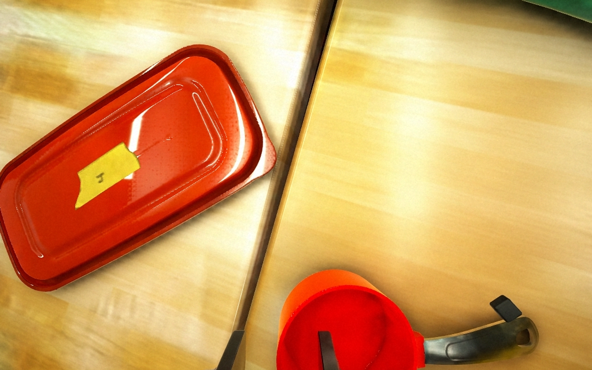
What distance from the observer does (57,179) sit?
0.193m

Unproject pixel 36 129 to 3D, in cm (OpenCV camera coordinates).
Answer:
(-22.9, -4.9, 21.6)

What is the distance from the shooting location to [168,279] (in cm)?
19.0

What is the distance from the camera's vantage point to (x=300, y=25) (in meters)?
0.179

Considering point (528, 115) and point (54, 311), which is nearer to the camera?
point (528, 115)

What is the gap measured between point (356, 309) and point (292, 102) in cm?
14.8

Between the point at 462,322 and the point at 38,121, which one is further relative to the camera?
the point at 38,121

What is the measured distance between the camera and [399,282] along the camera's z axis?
0.160 meters

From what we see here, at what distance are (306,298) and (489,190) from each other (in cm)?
13.1

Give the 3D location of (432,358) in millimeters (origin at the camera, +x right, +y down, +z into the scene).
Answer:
(70, 90, 126)

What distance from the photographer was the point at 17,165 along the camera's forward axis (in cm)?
21.0

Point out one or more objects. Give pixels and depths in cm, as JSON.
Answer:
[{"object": "red lid", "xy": [168, 166], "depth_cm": 17.7}]

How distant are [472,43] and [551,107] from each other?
0.061 meters

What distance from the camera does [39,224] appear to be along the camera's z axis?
0.195 m

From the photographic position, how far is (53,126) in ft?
0.700

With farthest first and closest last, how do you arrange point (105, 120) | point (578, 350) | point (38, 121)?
point (38, 121)
point (105, 120)
point (578, 350)

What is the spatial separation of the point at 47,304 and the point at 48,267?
4.3 cm

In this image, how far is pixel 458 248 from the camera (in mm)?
155
